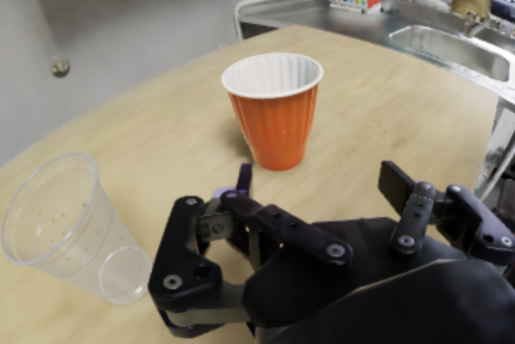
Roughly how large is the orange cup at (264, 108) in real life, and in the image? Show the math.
Real span ≈ 12.0 cm
Opposite edges: (254, 157), (276, 53)
Span in pixels = √((276 - 254)² + (157 - 53)²) = 106 px
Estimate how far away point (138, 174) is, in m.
0.307
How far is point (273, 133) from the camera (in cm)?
23.5
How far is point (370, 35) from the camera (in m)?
0.659
